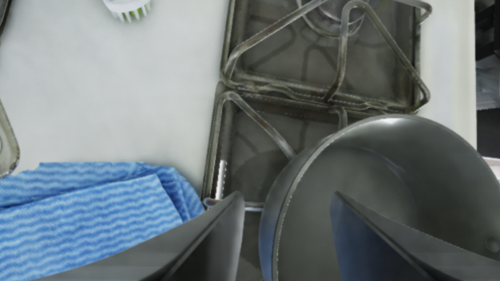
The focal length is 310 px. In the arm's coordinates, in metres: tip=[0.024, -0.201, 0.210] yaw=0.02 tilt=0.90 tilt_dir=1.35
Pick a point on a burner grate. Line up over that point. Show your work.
Burner grate: at (223, 73)
Going straight down, the gripper lands at: (229, 185)
Offset right in the picture ≈ -0.011 m
Offset up in the picture ≈ 0.102 m
Picture right, in the arm's axes = (cos(yaw), sin(yaw)) = (cos(0.02), sin(0.02)) = (1.000, 0.020)
Picture up, in the arm's axes = (-sin(yaw), cos(yaw)) = (-0.020, 1.000)
Move = offset right * picture right + offset up * picture up = -0.011 * (1.000, 0.020) + 0.102 * (-0.020, 1.000) = (-0.013, 0.102) m
Target = tip + move = (0.024, -0.201) + (-0.013, 0.102) = (0.011, -0.099) m
Distance to move = sqrt((-0.013)^2 + 0.102^2) = 0.103 m
Lined up before moving (within 0.02 m)? 0.103 >= 0.02, so no
